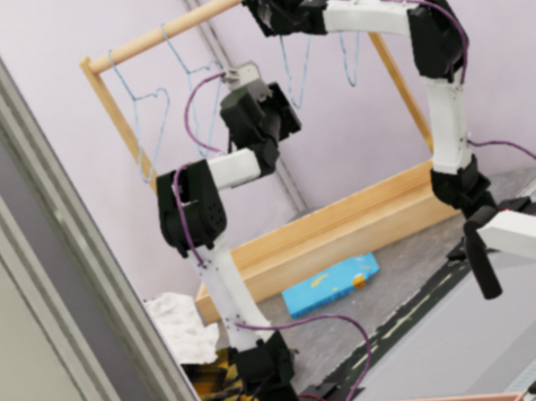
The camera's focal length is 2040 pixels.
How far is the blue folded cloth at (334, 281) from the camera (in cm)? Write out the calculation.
Actual size: about 19.0 cm
Opposite edges: (286, 306), (375, 262)
Size in pixels = sqrt((375 - 286)^2 + (306 - 262)^2) = 99 px
Depth = focal length * actual size / size in pixels = 2040 * 19.0 / 99 = 391.5 cm
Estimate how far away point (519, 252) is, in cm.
279.3
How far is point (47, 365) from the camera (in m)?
2.905
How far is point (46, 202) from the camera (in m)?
2.864
